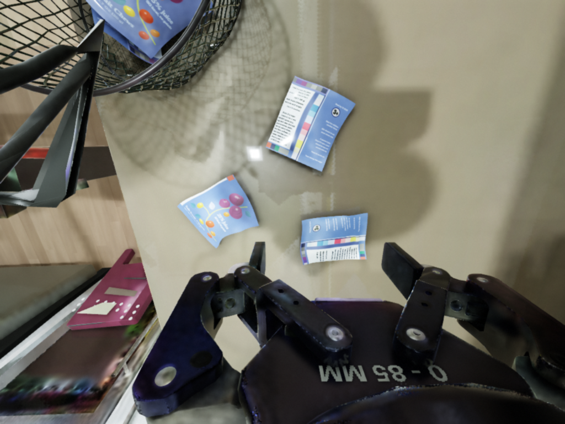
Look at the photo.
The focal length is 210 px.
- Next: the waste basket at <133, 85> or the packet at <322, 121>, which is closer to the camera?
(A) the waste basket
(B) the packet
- A
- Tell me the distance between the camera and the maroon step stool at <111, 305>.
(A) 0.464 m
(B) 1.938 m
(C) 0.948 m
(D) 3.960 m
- C
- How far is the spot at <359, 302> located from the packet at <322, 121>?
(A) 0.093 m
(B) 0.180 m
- B
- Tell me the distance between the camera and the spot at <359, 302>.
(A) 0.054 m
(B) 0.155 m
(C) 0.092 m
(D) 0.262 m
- C
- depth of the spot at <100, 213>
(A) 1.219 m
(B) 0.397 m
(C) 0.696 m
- A
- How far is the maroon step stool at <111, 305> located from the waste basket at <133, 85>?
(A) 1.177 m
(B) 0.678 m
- A
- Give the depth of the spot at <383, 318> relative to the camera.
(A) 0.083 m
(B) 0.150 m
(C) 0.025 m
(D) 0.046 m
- A
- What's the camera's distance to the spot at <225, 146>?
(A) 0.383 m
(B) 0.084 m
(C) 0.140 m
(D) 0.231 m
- D
